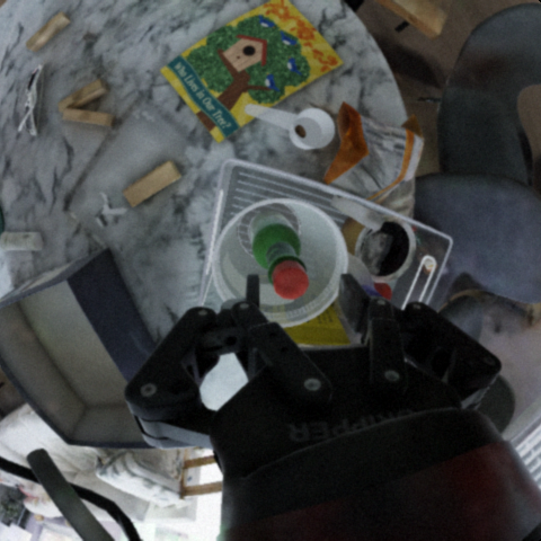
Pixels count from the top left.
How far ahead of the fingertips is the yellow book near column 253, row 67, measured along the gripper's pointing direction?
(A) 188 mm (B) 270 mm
A
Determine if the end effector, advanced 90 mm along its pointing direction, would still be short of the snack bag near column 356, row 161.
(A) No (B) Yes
B
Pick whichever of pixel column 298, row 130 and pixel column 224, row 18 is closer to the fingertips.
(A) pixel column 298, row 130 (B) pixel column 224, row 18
A
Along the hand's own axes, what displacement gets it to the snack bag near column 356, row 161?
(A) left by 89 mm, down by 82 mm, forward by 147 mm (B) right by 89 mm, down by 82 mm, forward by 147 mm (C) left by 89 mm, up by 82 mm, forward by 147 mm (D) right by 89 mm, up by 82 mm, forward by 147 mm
D
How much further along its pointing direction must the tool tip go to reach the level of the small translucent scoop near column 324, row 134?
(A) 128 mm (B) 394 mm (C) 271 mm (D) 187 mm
D
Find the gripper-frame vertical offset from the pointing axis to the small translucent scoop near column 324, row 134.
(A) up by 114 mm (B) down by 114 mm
A
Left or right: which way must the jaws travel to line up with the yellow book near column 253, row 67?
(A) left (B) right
A
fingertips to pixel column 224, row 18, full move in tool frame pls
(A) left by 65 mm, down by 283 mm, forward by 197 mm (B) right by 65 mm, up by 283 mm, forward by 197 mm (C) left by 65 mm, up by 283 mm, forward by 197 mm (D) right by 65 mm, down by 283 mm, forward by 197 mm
C
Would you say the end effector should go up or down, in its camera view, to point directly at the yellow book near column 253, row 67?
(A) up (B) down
A
